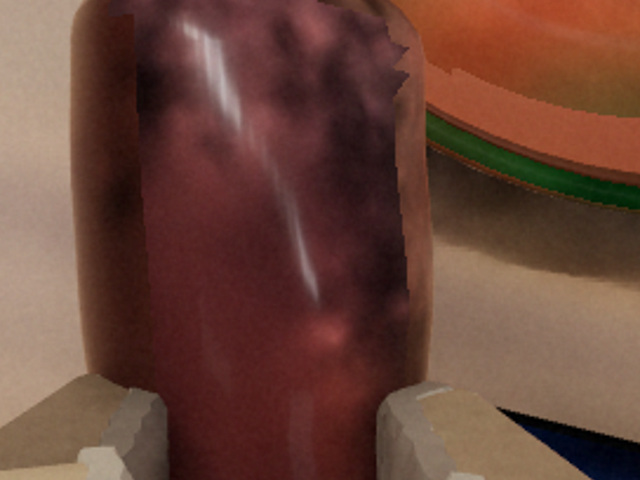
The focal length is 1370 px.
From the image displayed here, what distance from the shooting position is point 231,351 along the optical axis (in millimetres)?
146

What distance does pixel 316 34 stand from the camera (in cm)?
15.0

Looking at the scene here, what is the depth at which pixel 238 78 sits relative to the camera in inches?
5.71

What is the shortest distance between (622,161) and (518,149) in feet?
0.08

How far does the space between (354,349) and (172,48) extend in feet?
0.12

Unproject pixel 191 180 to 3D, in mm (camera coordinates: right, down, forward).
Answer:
(-14, -6, 145)

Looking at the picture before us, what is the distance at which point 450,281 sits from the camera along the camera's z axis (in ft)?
0.89

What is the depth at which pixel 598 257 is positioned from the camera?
0.901ft

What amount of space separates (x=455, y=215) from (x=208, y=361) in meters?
0.13

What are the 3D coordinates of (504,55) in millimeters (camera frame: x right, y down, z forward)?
(34, -34, 257)

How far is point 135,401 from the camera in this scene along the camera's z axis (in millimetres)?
146

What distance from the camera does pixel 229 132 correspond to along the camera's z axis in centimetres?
14.5

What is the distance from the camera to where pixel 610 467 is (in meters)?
0.25

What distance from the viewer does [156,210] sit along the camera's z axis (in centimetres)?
14.7

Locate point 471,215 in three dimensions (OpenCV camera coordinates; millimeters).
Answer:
(30, -5, 272)

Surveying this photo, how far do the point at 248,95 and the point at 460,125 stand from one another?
3.33 inches

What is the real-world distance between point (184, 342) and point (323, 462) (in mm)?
21
